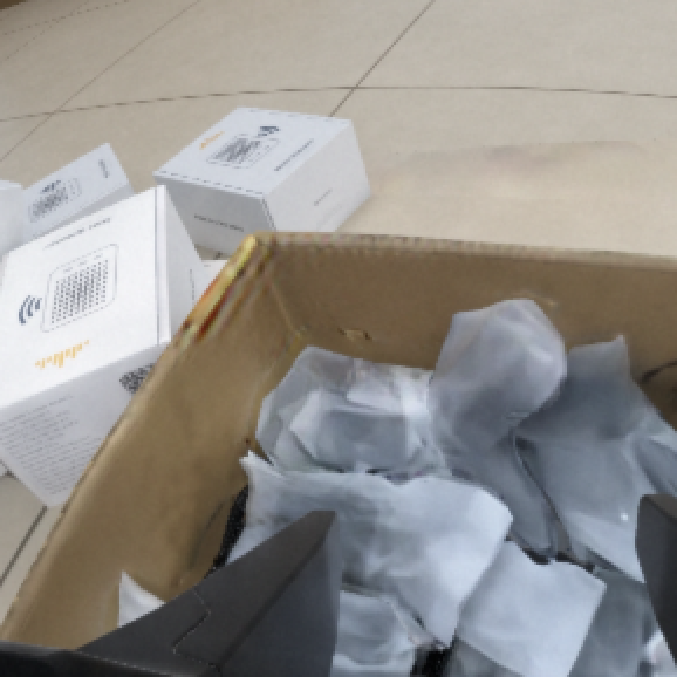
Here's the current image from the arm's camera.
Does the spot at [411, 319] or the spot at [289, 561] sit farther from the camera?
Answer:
the spot at [411, 319]
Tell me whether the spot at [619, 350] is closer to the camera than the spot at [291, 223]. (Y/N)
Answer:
Y
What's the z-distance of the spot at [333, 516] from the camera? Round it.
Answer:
around 0.10 m
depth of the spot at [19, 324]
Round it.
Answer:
around 0.38 m
